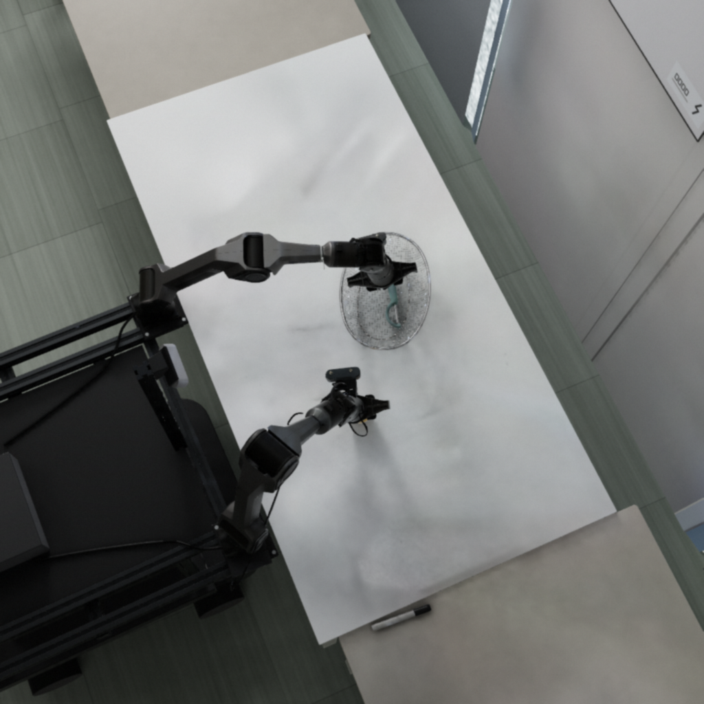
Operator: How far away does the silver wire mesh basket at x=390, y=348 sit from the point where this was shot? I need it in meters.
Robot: 2.28 m
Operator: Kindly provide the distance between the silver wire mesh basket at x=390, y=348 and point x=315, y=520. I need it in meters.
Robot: 0.43 m
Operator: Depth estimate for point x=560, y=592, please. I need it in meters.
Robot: 2.18 m
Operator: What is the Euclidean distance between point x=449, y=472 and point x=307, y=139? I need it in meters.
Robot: 0.95 m
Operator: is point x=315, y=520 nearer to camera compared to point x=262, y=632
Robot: yep
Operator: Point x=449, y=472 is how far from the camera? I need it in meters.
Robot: 2.26 m
